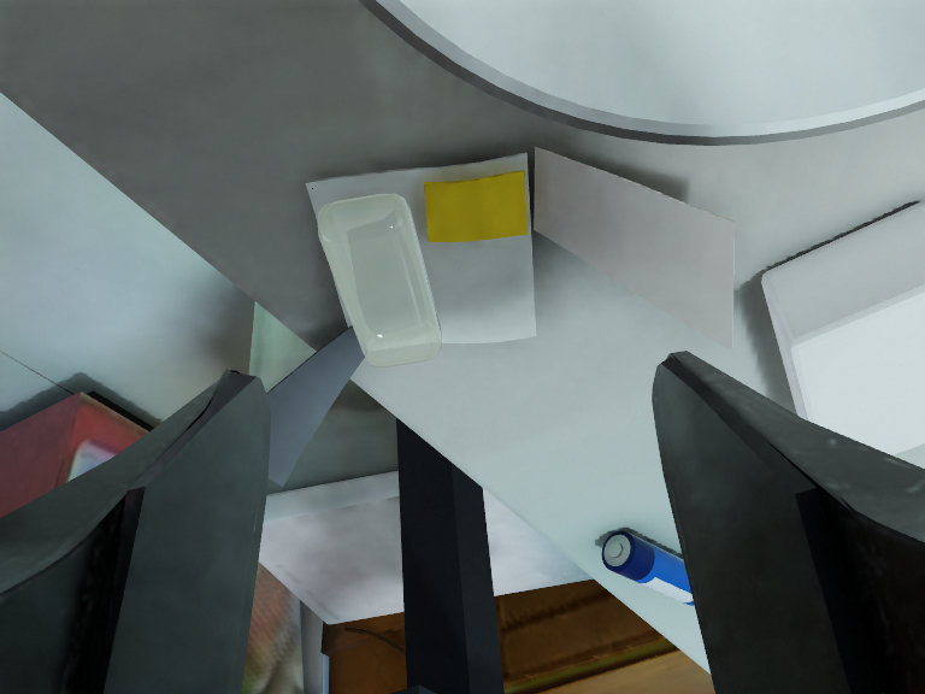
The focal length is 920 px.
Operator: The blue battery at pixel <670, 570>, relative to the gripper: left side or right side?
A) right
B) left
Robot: A
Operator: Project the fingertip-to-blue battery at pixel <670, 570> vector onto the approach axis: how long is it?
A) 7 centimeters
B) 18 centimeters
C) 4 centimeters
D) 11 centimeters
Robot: C
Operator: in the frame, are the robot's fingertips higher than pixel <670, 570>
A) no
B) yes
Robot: B
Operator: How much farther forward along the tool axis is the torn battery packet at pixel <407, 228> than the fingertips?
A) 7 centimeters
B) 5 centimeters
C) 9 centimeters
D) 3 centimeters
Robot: B
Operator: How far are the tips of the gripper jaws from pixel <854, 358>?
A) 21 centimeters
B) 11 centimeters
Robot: B
